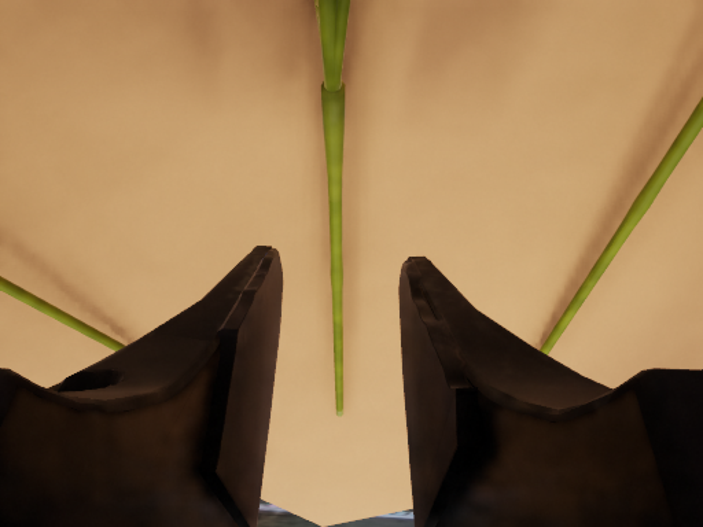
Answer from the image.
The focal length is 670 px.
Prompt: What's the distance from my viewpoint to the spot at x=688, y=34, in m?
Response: 0.160

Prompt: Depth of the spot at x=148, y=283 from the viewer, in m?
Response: 0.249

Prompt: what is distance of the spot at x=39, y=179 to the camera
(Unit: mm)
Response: 201

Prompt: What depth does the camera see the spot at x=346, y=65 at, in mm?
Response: 167

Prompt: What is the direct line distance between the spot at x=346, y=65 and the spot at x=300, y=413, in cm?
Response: 23.0

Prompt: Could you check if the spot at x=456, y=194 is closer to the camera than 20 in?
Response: yes

